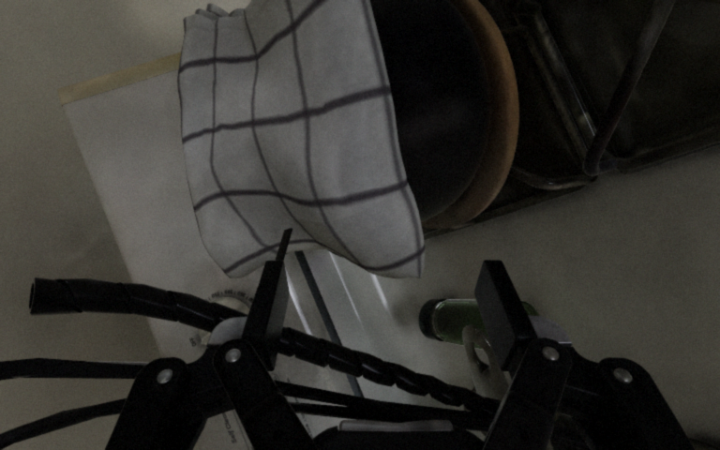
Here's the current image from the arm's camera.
The scene depth at the point at (182,9) is 66cm.
Taking depth into account, the point at (597,368) and the white checked tea towel at pixel (320,108) are 13cm apart.
Between the point at (637,22) and the point at (382,92), the one closer to the camera is the point at (382,92).
The distance from the point at (352,223) to the point at (182,9) is 74cm.
The white checked tea towel at pixel (320,108) is at a depth of 14cm.
Along the camera's viewing axis, the point at (239,377) is 10cm out.
The point at (382,92) lies at a distance from the point at (637,22) of about 16cm.
Seen from the camera, the point at (352,223) lies at a depth of 15cm.
